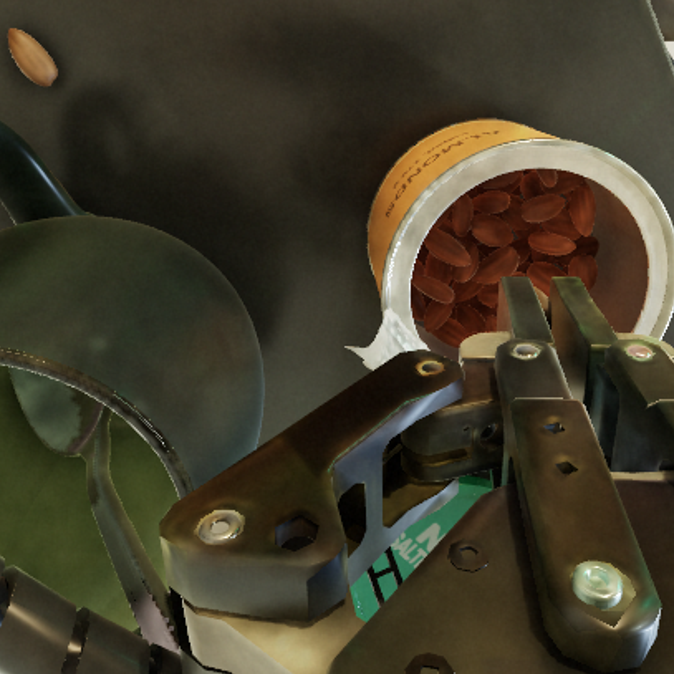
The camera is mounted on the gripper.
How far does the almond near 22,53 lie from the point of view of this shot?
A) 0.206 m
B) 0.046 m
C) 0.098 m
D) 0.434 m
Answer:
A) 0.206 m
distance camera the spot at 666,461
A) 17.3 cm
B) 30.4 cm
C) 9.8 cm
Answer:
C) 9.8 cm
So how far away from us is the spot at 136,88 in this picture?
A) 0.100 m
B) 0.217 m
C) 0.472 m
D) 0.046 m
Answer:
B) 0.217 m
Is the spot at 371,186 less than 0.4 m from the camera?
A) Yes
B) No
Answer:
A) Yes
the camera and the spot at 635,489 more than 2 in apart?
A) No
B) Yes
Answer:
B) Yes
